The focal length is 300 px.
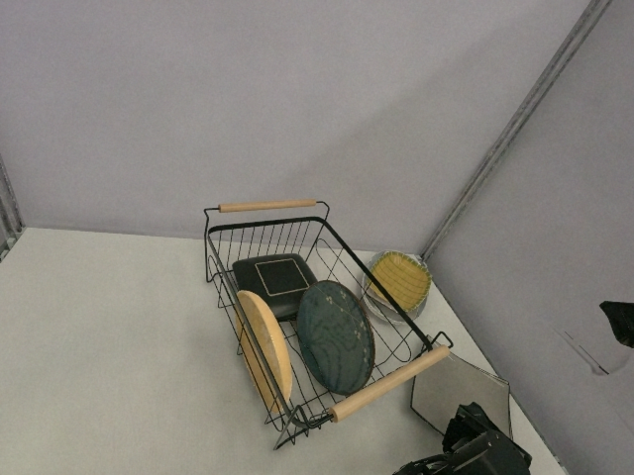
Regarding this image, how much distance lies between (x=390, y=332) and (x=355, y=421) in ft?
0.828

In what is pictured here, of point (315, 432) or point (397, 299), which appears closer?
point (315, 432)

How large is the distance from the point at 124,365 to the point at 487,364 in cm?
83.5

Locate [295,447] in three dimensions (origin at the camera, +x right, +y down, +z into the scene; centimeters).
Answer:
(-3.6, 35.8, 50.8)

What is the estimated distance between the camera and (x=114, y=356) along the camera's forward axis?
53.3 cm

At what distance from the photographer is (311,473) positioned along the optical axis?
486 mm

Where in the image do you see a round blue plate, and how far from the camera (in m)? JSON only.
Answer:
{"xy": [343, 362], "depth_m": 0.571}

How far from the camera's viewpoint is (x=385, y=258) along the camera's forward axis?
3.041 feet

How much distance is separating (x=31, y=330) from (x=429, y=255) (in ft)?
3.627

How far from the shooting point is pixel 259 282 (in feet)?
2.213

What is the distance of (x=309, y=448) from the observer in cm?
51.3

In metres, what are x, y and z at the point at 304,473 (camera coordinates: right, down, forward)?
(-0.020, 0.382, 0.483)

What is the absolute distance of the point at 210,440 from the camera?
1.575 feet

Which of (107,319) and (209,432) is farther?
(107,319)

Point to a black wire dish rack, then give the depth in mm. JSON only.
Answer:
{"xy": [387, 382], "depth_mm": 423}

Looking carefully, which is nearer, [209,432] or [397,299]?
[209,432]

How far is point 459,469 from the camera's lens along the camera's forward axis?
329 mm

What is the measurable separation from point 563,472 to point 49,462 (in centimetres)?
91.4

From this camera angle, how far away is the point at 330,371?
23.24 inches
